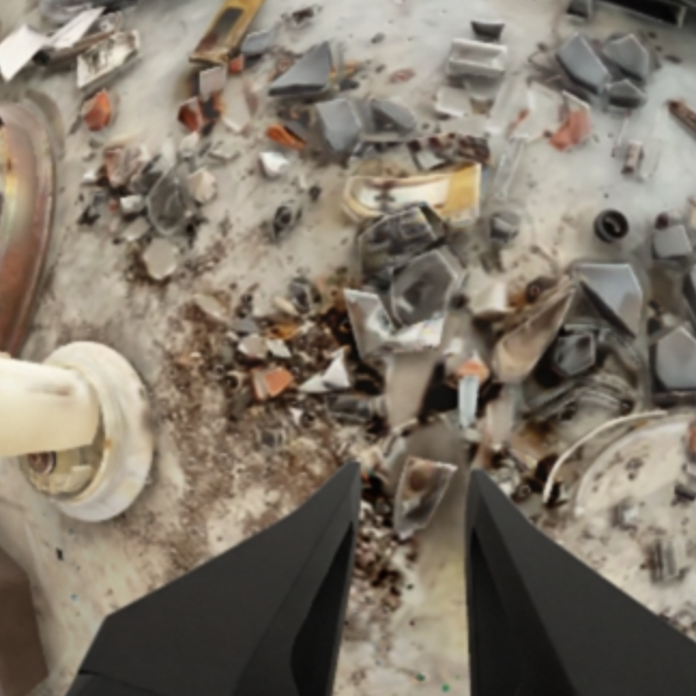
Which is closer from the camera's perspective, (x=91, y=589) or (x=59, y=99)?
(x=91, y=589)

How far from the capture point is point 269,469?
6.72 inches

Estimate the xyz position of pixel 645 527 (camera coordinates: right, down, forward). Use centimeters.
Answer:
(11.0, 6.9, 14.8)

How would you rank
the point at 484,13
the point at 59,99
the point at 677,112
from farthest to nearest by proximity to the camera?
the point at 59,99
the point at 484,13
the point at 677,112

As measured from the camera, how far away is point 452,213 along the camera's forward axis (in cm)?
17.1

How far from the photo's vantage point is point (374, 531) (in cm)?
16.2

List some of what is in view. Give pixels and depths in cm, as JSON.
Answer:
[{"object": "cream plastic component", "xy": [22, 404], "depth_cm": 12.6}, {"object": "light grey shard", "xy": [609, 280], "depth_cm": 15.7}]

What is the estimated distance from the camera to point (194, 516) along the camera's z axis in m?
0.172

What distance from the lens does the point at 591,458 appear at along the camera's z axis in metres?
0.155

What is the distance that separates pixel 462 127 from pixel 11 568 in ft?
0.922

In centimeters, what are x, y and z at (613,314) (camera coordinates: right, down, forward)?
(9.6, -1.2, 15.6)

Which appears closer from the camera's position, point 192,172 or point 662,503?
point 662,503

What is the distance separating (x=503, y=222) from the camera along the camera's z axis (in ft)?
0.564

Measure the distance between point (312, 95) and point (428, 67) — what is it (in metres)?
0.053

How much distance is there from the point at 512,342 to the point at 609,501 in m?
0.070

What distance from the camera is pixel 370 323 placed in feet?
0.547

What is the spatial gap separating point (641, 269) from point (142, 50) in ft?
0.878

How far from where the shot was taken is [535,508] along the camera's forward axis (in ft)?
0.510
